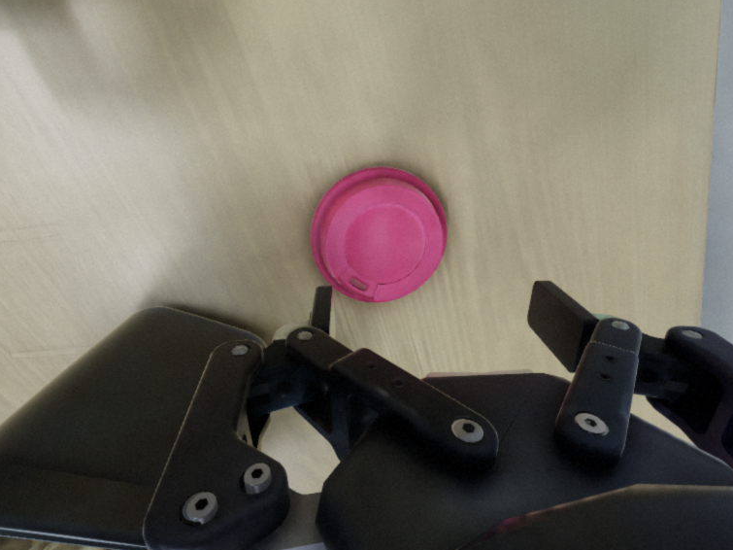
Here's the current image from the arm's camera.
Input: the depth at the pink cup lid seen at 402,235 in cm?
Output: 24.1 cm.
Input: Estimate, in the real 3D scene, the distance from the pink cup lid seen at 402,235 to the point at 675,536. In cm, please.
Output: 21.3 cm.
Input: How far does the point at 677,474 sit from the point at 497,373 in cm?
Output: 4.0 cm.
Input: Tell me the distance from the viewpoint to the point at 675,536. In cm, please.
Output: 3.4 cm.
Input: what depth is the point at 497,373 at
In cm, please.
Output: 9.9 cm.
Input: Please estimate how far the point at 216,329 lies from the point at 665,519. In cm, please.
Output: 25.2 cm.
